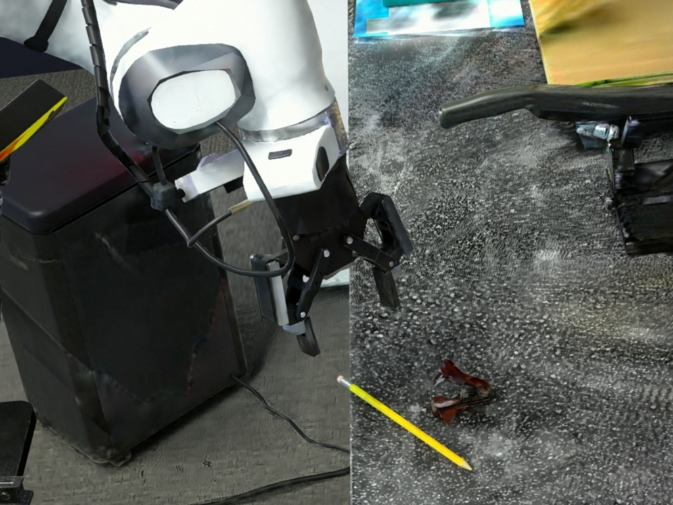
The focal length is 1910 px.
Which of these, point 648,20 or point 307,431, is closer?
point 648,20

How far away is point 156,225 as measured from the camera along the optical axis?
2.946 m

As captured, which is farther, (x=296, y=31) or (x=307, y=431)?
(x=307, y=431)

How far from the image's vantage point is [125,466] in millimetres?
3099

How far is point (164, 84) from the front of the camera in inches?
60.76

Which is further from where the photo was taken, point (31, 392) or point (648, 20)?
point (31, 392)

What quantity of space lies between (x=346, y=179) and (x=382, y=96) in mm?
607

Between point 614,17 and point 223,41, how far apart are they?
78.6 cm

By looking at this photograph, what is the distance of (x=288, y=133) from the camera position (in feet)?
5.220

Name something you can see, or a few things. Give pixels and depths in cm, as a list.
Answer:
- pencil [351, 387]: 179.8 cm
- dark red staple remover [473, 389]: 175.2 cm

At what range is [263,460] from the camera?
306.5cm

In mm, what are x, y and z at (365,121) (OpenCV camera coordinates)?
(34, -150, 2203)

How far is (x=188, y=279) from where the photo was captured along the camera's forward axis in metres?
3.033

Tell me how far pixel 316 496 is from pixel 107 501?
0.338m

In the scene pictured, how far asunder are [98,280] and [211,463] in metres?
0.378

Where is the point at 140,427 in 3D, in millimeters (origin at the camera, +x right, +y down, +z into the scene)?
(-316, 281, 3081)

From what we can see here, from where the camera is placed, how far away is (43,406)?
3128 millimetres

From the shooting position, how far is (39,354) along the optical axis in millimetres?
3024
